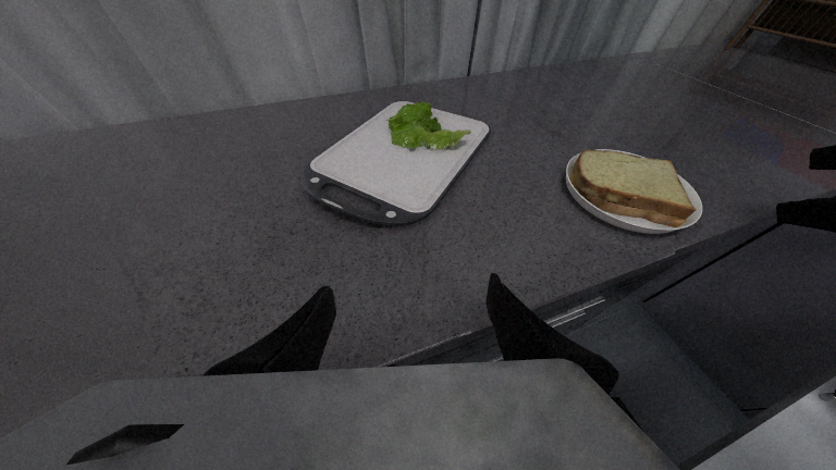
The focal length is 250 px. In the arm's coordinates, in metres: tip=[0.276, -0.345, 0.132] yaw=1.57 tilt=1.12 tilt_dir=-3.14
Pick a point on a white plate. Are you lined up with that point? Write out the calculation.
White plate: pixel (692, 219)
Spot straight below the gripper: (414, 344)
Error right in the picture ~ 0.375 m
Error up in the picture ~ 0.158 m
Picture right, in the arm's axes = (cos(yaw), sin(yaw)) = (cos(1.57), sin(1.57)) = (0.001, 1.000)
Picture up, in the arm's axes = (-sin(yaw), cos(yaw)) = (-1.000, 0.001)
Move = error right * picture right + error up * picture up = 0.375 * (0.001, 1.000) + 0.158 * (-1.000, 0.001) = (-0.158, 0.375) m
Target = tip + move = (0.276, -0.345) + (-0.158, 0.375) = (0.118, 0.030) m
Length of the move = sqrt((-0.158)**2 + 0.375**2) = 0.407 m
Lined up (within 0.02 m)? 0.407 >= 0.02, so no
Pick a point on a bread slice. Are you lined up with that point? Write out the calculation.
Bread slice: pixel (637, 187)
Spot straight below the gripper: (414, 344)
Error right in the picture ~ 0.305 m
Error up in the picture ~ 0.196 m
Picture right, in the arm's axes = (cos(yaw), sin(yaw)) = (cos(1.57), sin(1.57)) = (0.001, 1.000)
Picture up, in the arm's axes = (-sin(yaw), cos(yaw)) = (-1.000, 0.001)
Move = error right * picture right + error up * picture up = 0.305 * (0.001, 1.000) + 0.196 * (-1.000, 0.001) = (-0.196, 0.305) m
Target = tip + move = (0.276, -0.345) + (-0.196, 0.305) = (0.080, -0.040) m
Length of the move = sqrt((-0.196)**2 + 0.305**2) = 0.363 m
Lined up (within 0.02 m)? 0.363 >= 0.02, so no
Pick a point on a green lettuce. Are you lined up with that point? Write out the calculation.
Green lettuce: pixel (404, 131)
Spot straight below the gripper: (414, 344)
Error right in the picture ~ -0.024 m
Error up in the picture ~ 0.380 m
Picture right, in the arm's axes = (cos(yaw), sin(yaw)) = (cos(1.57), sin(1.57)) = (0.001, 1.000)
Picture up, in the arm's axes = (-sin(yaw), cos(yaw)) = (-1.000, 0.001)
Move = error right * picture right + error up * picture up = -0.024 * (0.001, 1.000) + 0.380 * (-1.000, 0.001) = (-0.380, -0.024) m
Target = tip + move = (0.276, -0.345) + (-0.380, -0.024) = (-0.104, -0.369) m
Length of the move = sqrt((-0.380)**2 + (-0.024)**2) = 0.381 m
Lined up (within 0.02 m)? 0.381 >= 0.02, so no
